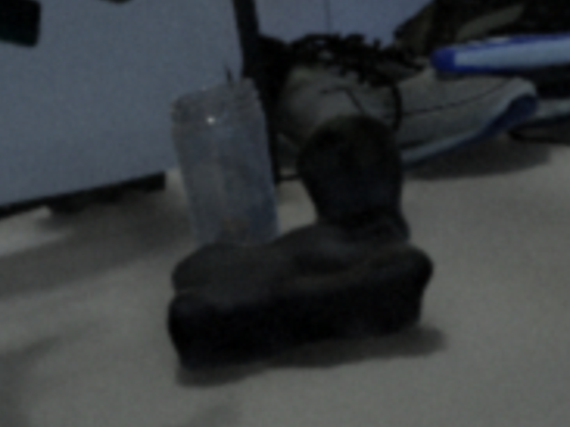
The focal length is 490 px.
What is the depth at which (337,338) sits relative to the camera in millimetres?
216

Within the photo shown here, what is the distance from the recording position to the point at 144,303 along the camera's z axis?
0.876 feet

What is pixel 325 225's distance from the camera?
248mm

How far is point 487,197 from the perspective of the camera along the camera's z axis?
0.348m

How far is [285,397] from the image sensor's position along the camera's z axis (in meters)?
0.191

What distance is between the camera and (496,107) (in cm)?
37.9

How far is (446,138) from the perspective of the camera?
1.259 feet

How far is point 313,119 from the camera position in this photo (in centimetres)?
43.0
